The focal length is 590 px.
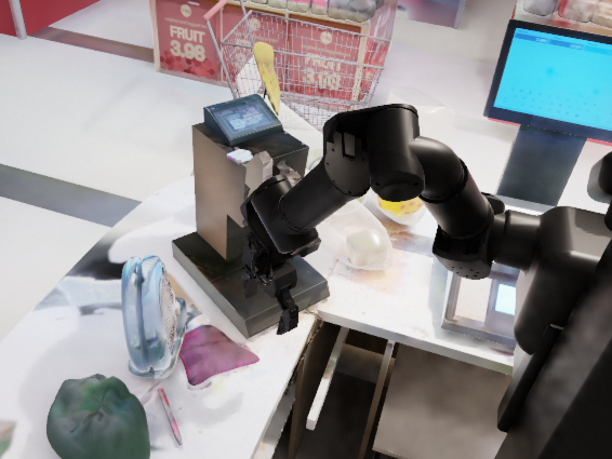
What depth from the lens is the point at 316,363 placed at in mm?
1835

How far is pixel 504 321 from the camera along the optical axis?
140.6 centimetres

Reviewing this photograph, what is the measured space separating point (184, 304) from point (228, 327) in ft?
0.415

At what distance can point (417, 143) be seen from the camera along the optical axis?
81.5cm

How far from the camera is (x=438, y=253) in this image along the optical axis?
1.009 m

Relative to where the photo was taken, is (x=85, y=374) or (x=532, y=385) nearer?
(x=532, y=385)

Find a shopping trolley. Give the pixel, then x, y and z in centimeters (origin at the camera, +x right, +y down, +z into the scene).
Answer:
[243,85], at (-29.3, -67.7, 277.2)

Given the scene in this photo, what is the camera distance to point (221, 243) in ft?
4.852

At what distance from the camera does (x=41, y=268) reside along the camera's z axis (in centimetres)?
255.8

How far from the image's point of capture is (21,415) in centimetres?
117.1

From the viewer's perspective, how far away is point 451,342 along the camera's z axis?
1418 millimetres

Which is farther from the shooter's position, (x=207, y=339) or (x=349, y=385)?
(x=349, y=385)

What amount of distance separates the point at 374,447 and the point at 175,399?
22.74 inches

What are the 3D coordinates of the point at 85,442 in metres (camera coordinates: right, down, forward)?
(-0.396, 0.383, 1.050)

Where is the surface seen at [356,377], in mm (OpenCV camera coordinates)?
(192, 566, 2234)

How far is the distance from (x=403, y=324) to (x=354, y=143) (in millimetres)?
696

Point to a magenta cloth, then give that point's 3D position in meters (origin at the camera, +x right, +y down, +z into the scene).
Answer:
[196,354], at (-0.247, 0.282, 1.317)

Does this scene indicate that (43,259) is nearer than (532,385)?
No

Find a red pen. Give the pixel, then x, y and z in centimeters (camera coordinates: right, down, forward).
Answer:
[177, 435], at (-25.2, 40.7, 115.0)

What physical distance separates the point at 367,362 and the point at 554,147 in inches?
44.04

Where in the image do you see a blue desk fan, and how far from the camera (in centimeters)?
[153,296], 114.9 centimeters
